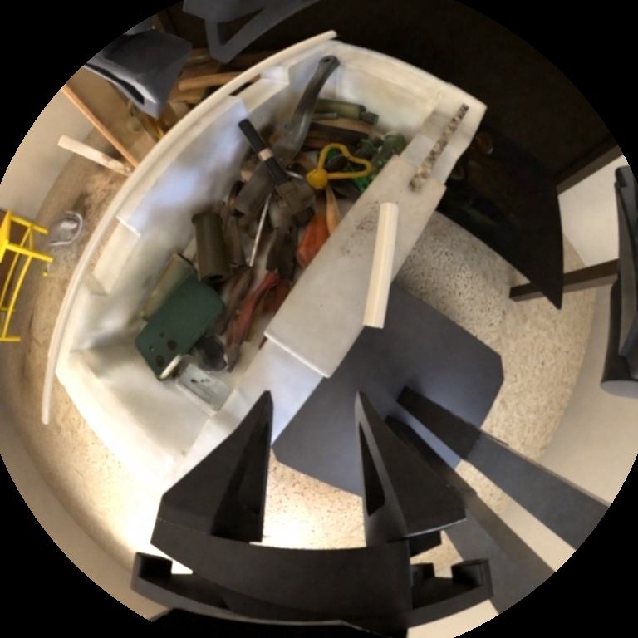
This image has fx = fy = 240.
nearer item, the green phone seen at 160,350 vs pixel 312,488:
The green phone seen at 160,350
the dark gray wrench seen at 301,126 / the green phone seen at 160,350 distance:
41 centimeters
direct distance pixel 312,488–pixel 57,385:
173 centimeters
farthest of the dark gray wrench seen at 301,126 and pixel 57,385:
Pixel 57,385
depth at pixel 123,274:
25 centimeters
pixel 121,280 depth from viewpoint:
25 centimeters
camera range to pixel 518,154:
56 centimeters
Distance (pixel 518,154, pixel 513,390):
106 centimeters
